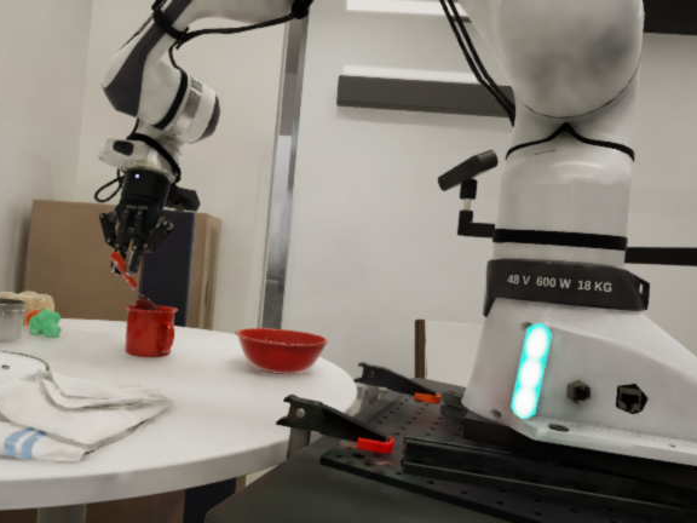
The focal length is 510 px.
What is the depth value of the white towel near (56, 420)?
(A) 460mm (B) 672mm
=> A
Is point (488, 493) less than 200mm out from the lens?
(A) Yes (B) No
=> B
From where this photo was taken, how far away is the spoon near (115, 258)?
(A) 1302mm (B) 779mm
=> B
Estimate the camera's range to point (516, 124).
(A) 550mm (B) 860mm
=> A
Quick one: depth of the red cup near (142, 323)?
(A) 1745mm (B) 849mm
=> B
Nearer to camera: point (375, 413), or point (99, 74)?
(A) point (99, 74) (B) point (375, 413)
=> B
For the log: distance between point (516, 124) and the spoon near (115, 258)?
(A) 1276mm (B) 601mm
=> B
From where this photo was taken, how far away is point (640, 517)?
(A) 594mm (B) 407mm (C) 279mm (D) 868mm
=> B
